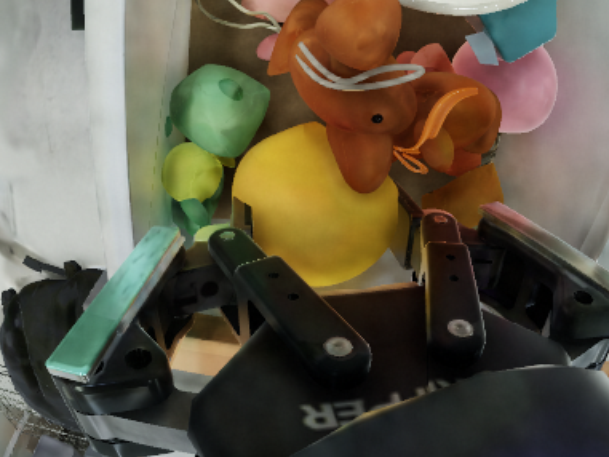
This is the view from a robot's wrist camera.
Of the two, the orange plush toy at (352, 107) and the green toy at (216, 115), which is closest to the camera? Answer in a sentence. Measured from the camera, the closer of the orange plush toy at (352, 107) and the green toy at (216, 115) is the orange plush toy.
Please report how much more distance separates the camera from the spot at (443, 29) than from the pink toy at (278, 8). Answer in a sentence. Relative to the pink toy at (278, 8), the spot at (443, 29) is further back by 2.3 centimeters.
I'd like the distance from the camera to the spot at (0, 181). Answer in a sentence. In camera coordinates, the spot at (0, 181) has a depth of 74.8 centimeters.
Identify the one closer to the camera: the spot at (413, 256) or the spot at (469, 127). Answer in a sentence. Comparing the spot at (413, 256) with the spot at (469, 127), the nearer to the camera is the spot at (469, 127).
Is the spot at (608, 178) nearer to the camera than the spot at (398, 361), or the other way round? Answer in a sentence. Comparing the spot at (398, 361) and the spot at (608, 178), the smaller distance from the camera belongs to the spot at (398, 361).
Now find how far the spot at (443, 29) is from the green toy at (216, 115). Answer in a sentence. In the real scene, the green toy at (216, 115) and the spot at (443, 29) are separated by 10.9 centimeters, point to point.
